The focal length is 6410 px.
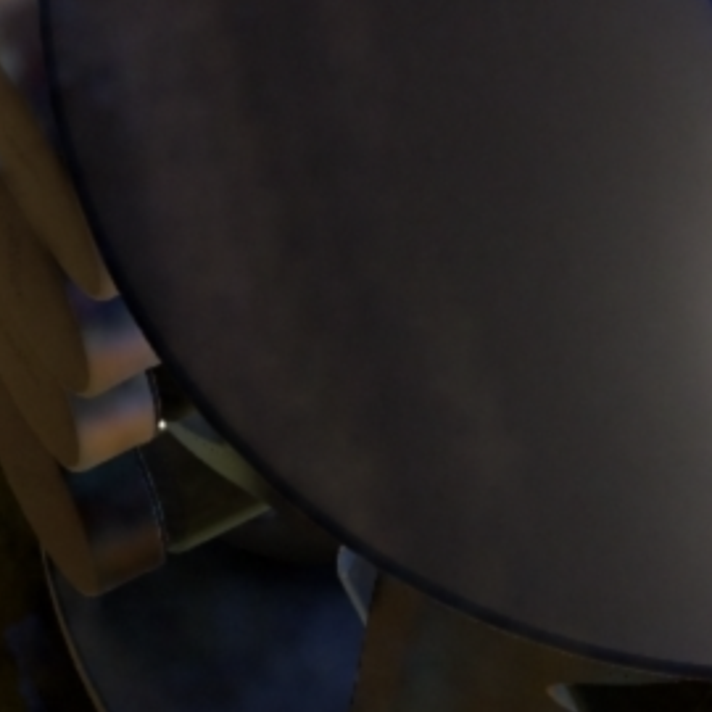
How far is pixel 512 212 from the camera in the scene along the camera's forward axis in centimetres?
80.7

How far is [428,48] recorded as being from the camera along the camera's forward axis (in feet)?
2.661

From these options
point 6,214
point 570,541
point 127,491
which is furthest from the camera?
point 127,491

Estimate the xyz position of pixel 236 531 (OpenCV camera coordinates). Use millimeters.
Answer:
(-21, 30, 1107)

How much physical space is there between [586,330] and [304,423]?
0.037 m

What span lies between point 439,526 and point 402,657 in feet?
0.496

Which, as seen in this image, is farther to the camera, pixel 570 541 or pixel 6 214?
pixel 6 214

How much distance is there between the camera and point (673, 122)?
2.653 feet

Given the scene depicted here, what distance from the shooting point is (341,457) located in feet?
2.642

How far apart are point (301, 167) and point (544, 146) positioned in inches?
1.21

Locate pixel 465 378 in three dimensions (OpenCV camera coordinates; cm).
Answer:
(1.4, 0.3, 80.5)

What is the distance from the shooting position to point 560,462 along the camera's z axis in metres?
0.804

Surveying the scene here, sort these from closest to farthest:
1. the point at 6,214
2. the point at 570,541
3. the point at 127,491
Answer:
the point at 570,541 → the point at 6,214 → the point at 127,491

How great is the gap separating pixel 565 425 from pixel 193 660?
31.9cm

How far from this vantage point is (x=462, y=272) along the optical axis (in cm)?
80.6

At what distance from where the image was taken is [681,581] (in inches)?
31.61

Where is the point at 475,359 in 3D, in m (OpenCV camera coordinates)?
(0.015, 0.000, 0.805)

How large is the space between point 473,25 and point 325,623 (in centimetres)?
31.9

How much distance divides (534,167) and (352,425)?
0.131 ft

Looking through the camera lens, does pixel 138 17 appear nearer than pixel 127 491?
Yes

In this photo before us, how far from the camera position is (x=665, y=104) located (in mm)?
809

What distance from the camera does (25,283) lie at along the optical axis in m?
0.911
